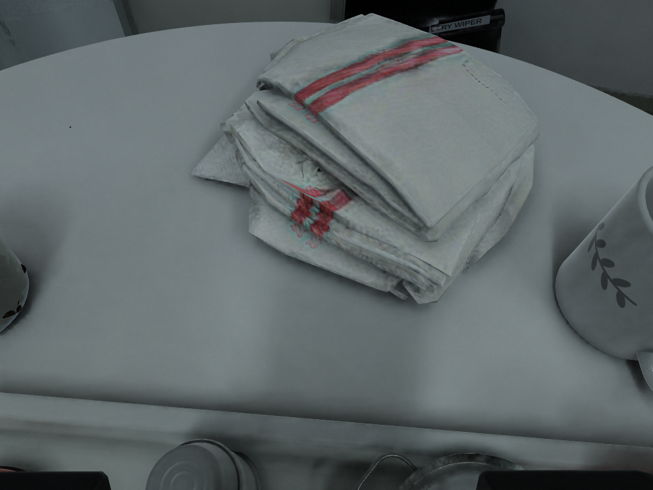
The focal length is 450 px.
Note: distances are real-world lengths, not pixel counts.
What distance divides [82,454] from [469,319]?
0.774 feet

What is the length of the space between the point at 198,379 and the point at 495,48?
57.2 centimetres

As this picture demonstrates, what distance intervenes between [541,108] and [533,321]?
0.211 meters

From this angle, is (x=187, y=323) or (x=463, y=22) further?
(x=463, y=22)

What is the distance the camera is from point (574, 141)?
0.378 m

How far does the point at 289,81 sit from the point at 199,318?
16.1 centimetres

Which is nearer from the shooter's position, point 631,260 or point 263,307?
point 631,260

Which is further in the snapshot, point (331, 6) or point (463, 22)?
point (331, 6)

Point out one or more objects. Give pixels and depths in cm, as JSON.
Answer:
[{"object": "small steel pot", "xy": [409, 481], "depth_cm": 19.8}, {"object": "towel", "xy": [407, 122], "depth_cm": 26.5}]

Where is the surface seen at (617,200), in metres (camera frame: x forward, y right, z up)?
(0.345, 0.224, 0.035)

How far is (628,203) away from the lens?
0.755ft

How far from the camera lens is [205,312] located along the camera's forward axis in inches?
11.29

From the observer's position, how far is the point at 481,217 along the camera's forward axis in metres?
0.276

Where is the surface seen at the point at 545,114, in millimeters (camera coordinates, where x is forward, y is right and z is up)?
(395, 193, 115)

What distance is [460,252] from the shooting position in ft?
0.838

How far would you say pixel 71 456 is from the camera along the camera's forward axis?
236 millimetres

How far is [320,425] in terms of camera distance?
223 mm

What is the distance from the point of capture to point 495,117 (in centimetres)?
29.5
